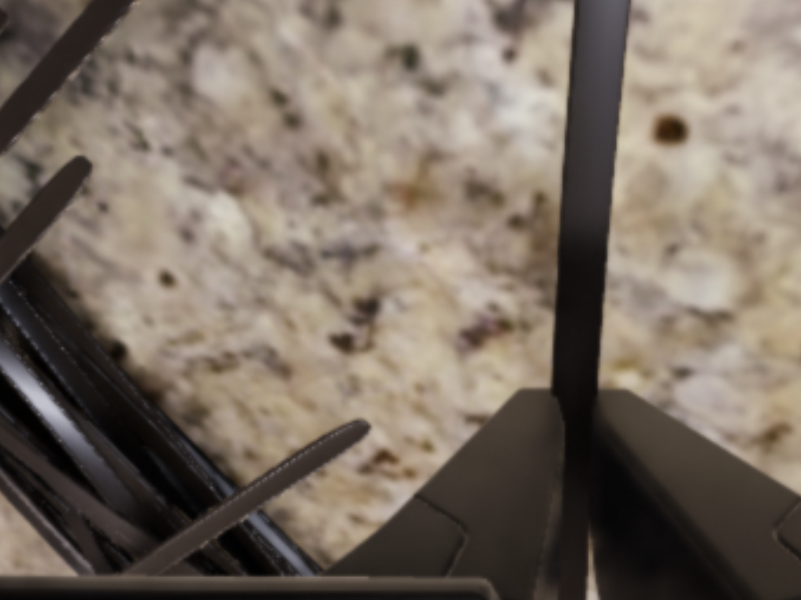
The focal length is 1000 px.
displacement to the zip tie located at x=53, y=83, fingertip origin, gripper axes
Measure in inches. A rough figure will do. Count right and up and forward as positive.
[-3, +1, +2]
